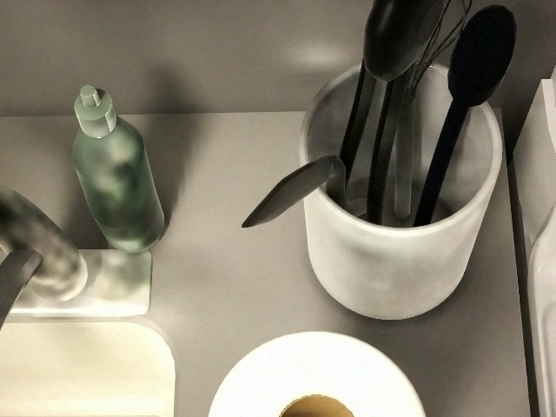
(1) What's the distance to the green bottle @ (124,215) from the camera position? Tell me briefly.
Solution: Somewhere near 71 centimetres.
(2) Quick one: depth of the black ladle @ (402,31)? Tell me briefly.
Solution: I'd estimate 48 centimetres.
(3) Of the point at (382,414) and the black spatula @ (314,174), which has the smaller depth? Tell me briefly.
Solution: the point at (382,414)
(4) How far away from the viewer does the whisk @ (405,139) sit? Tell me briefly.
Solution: Roughly 66 centimetres.
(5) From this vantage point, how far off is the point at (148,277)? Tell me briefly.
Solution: Around 76 centimetres.
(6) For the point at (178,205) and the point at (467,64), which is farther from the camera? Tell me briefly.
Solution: It would be the point at (178,205).
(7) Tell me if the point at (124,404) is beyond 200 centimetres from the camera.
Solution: No
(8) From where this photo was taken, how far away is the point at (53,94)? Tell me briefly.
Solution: 79 centimetres or so.
